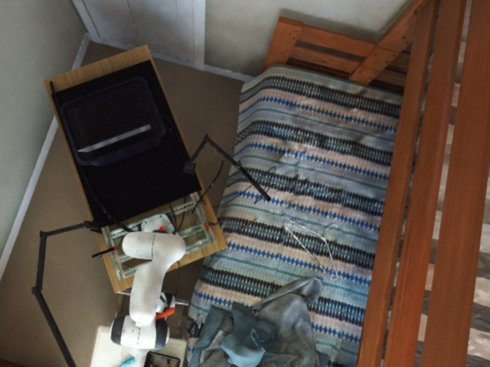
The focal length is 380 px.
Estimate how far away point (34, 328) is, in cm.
258.9
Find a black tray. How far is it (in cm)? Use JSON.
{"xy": [163, 358], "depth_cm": 191.2}
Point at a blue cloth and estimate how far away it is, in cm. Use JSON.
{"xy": [238, 345], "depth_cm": 182.9}
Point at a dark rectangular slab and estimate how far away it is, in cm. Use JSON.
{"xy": [121, 118], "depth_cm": 181.1}
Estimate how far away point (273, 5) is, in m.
2.06
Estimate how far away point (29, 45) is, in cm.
226.0
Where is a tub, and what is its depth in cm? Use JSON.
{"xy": [113, 154], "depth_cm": 178.4}
